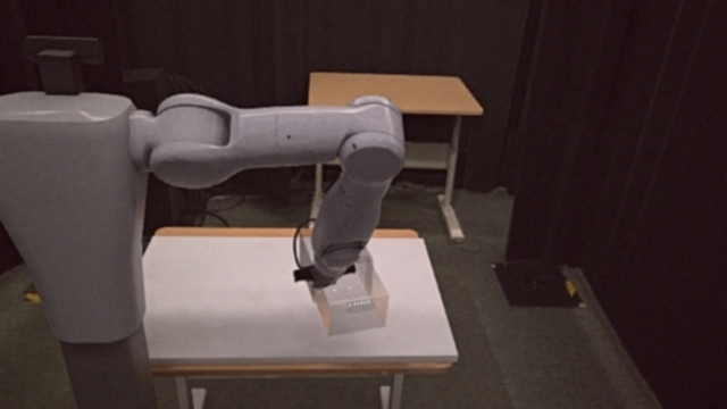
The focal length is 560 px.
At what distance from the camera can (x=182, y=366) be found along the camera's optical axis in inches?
48.67

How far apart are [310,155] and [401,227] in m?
2.308

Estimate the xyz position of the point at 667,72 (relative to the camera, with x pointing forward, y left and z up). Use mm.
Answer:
(2046, -1103, 480)

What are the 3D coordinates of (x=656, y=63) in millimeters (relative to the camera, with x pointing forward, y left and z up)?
(2167, -1125, 544)

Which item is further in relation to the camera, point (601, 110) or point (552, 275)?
point (552, 275)

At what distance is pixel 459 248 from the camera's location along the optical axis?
2.979 meters

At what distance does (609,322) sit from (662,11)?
4.277ft

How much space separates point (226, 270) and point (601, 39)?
5.703ft

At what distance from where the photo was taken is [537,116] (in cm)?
250.1

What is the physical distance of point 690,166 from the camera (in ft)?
6.276

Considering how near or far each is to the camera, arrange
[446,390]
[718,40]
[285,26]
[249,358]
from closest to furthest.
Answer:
[249,358], [718,40], [446,390], [285,26]

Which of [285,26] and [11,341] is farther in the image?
[285,26]

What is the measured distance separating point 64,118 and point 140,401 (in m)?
0.577

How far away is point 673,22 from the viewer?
6.764 feet

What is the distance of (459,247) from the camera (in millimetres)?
2989

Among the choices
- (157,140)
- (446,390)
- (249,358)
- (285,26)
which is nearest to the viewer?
(157,140)

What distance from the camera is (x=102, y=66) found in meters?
2.373

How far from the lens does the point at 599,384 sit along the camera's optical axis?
216.6 cm

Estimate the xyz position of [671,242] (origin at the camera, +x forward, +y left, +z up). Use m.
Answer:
(2.008, -1.099, -0.136)

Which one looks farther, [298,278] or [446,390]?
[446,390]

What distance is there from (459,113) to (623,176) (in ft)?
2.593

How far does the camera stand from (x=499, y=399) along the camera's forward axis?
6.808ft

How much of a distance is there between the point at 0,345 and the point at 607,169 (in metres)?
2.618
